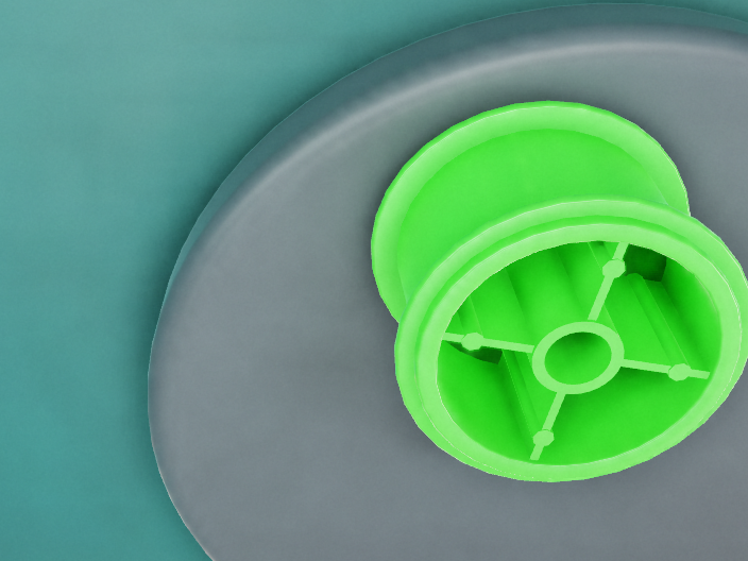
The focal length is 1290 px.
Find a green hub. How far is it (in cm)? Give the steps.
Pixel: (571, 279)
Edge pixels: (441, 134), (652, 457)
Size in pixels = √((652 − 441)² + (457 − 134)²) = 386 px
Real size ≈ 3.8 cm
Distance from the camera = focal length × real size / size in pixels = 1290 × 3.8 / 386 = 12.7 cm
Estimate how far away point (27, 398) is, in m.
0.171
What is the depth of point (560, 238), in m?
0.117
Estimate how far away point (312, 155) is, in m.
0.138
